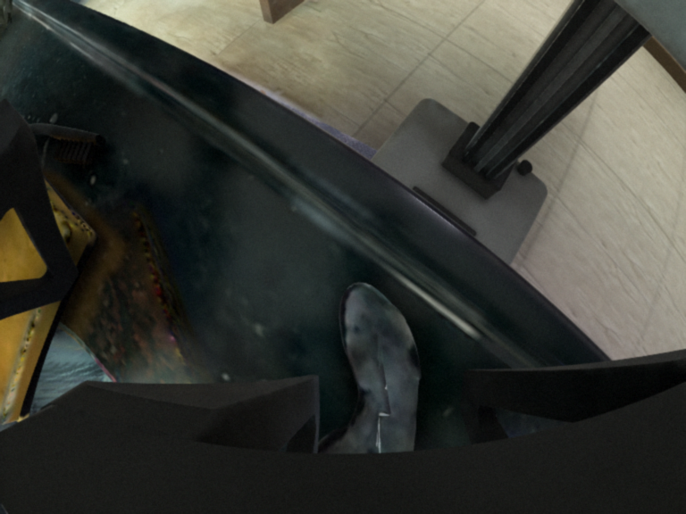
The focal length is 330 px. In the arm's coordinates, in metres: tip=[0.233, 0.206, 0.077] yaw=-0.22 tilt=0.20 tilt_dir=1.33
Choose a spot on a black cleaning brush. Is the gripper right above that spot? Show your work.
Black cleaning brush: at (80, 145)
Spot straight below the gripper: (388, 386)
Error right in the image ≈ -0.135 m
Error up in the image ≈ 0.095 m
Image right, in the arm's axes = (cos(yaw), sin(yaw)) = (cos(-0.22), sin(-0.22)) = (0.976, -0.218)
Image up, in the arm's axes = (-sin(yaw), cos(yaw)) = (0.218, 0.976)
Move = error right × image right + error up × image up = -0.135 × (0.976, -0.218) + 0.095 × (0.218, 0.976) = (-0.111, 0.122) m
Goal = tip + move = (0.233, 0.206) + (-0.111, 0.122) = (0.122, 0.328) m
Length of the move = √((-0.111)² + 0.122²) = 0.165 m
Lined up (within 0.02 m)? 0.165 ≥ 0.02, so no
